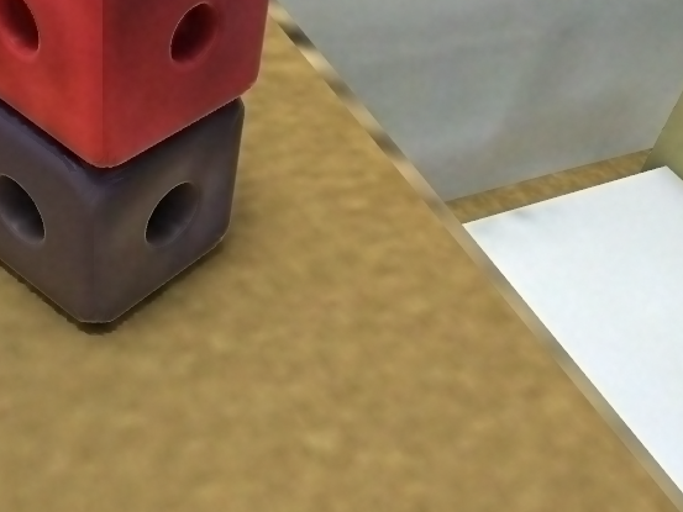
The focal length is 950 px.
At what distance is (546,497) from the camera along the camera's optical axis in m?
0.149

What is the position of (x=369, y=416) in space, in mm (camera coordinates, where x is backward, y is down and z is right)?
(-153, 26, 5)

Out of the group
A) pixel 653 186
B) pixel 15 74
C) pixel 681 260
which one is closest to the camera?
pixel 15 74

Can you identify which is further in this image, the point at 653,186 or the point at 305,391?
the point at 653,186

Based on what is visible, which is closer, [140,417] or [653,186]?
[140,417]

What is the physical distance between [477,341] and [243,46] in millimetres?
67

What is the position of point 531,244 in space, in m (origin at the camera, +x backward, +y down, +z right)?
(-0.354, -0.004, 0.070)

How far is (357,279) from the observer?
173 mm

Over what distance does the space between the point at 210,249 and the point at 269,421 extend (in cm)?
3.6

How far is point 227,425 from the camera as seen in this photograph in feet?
0.481

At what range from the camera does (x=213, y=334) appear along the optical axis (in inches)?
6.23

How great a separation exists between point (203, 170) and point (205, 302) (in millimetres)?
25

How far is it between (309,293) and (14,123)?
0.059 meters

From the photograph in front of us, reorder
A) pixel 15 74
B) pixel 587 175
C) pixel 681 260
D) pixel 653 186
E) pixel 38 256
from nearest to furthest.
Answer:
pixel 15 74 < pixel 38 256 < pixel 681 260 < pixel 653 186 < pixel 587 175

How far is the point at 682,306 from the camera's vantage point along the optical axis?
345mm

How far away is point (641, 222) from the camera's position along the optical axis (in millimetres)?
375

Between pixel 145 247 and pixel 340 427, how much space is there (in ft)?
0.138

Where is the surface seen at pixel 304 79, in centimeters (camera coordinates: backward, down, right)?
(-21.3, -3.9, -0.8)

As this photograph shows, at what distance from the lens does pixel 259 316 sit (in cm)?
16.3

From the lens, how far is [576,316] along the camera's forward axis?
332 mm

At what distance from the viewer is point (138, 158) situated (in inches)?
5.31

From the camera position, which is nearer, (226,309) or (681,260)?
(226,309)
